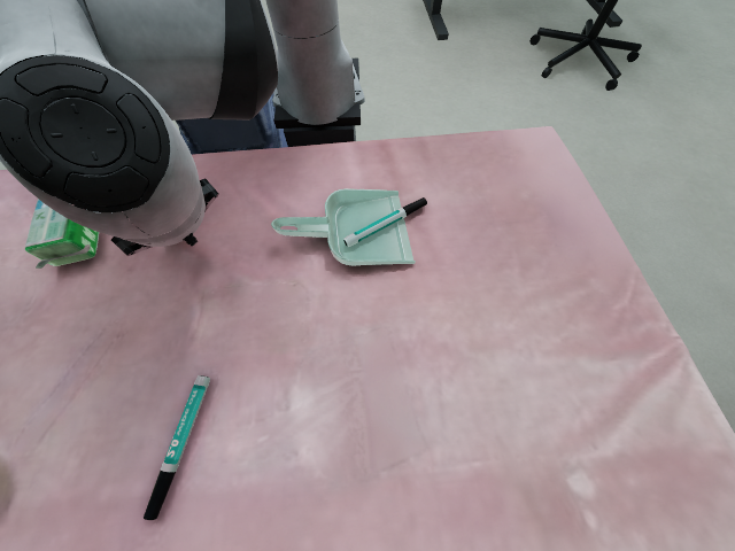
### How far from the marker pen at (172, 455) is the green dustpan at (354, 215)?
0.396 metres

### How far apart, point to point, are the point at (210, 121) and the point at (176, 66)?
0.609 metres

### Work out whether the green dustpan at (354, 215) or the marker pen at (172, 455) is the more distant one.
The green dustpan

### Give me the depth of the point at (176, 66).
0.200 metres

### Judge whether the point at (309, 111) lies more than 0.9 metres away from the camera.
No

